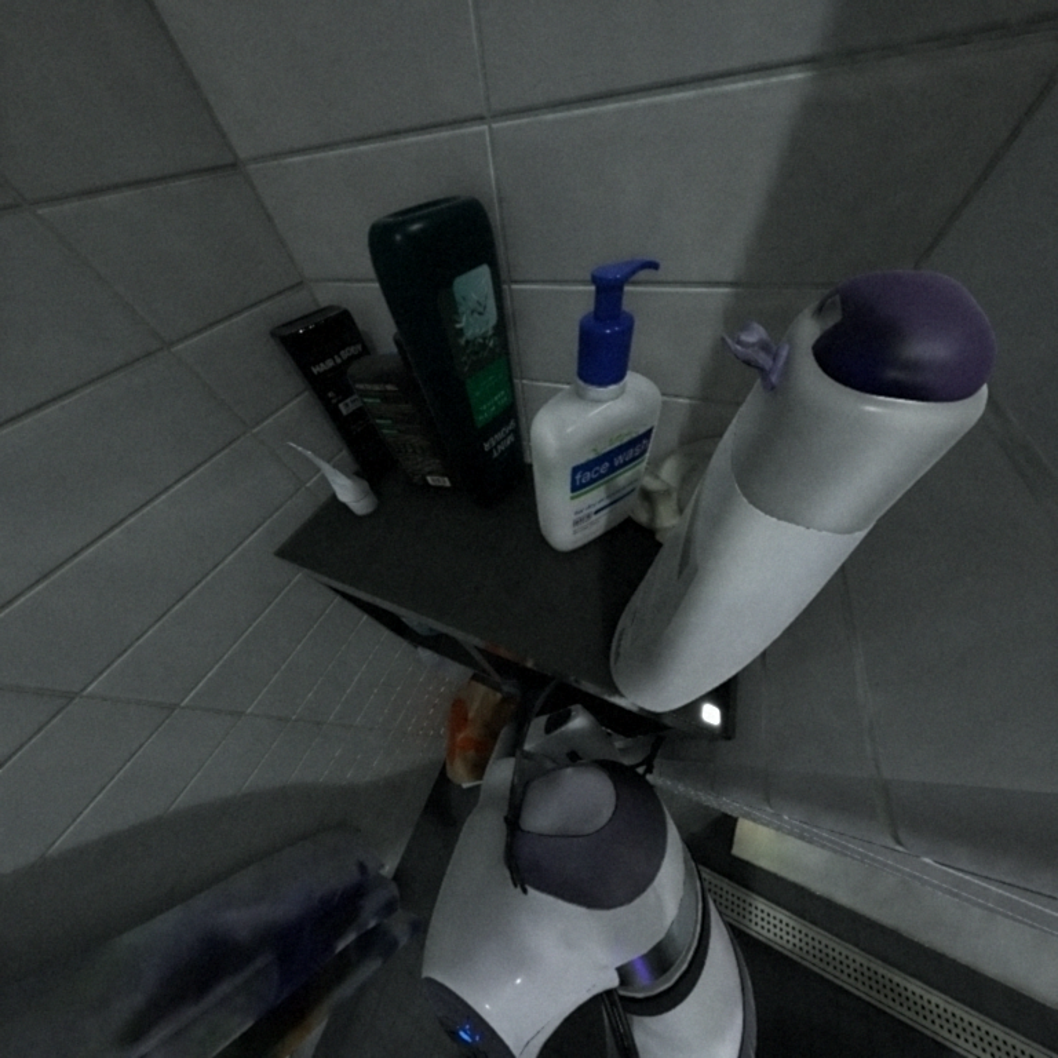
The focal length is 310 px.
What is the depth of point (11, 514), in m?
0.188
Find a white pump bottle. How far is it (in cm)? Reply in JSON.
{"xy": [594, 473], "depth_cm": 22.0}
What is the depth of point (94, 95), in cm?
17.8
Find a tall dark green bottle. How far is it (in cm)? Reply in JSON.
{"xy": [426, 254], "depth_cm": 16.5}
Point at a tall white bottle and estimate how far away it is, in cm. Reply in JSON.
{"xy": [763, 528], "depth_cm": 7.1}
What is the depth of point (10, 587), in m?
0.194
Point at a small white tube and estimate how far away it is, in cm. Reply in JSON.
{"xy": [354, 488], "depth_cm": 31.6}
